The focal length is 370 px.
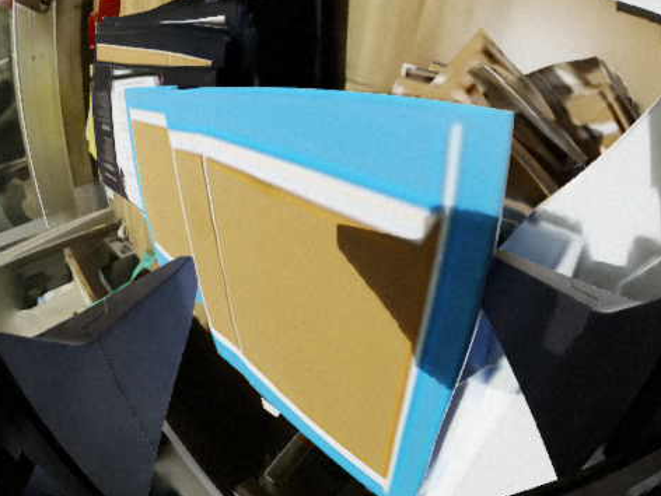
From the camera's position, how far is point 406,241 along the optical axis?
4.56 inches

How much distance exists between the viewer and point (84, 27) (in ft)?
2.745

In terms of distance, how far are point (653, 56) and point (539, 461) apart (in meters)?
0.239

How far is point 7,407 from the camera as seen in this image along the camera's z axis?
0.126 feet

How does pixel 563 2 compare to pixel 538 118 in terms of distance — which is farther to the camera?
pixel 563 2

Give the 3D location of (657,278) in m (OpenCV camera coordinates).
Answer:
(0.093, 0.009, 0.076)

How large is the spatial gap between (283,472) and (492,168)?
0.993ft

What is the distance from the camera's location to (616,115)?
125mm

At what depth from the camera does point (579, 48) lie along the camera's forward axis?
0.594 ft

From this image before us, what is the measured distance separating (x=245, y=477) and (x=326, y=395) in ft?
1.327

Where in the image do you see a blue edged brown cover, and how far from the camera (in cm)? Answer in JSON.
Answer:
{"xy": [394, 223], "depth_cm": 11.7}

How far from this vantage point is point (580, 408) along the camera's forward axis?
2.53 inches

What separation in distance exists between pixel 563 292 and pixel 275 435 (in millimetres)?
618

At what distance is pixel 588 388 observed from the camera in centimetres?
6.2

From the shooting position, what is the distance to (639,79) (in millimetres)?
161

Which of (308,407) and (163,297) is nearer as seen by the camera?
(163,297)

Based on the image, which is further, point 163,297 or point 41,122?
point 41,122

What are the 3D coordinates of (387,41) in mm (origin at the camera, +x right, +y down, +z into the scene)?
(48, -174, 276)
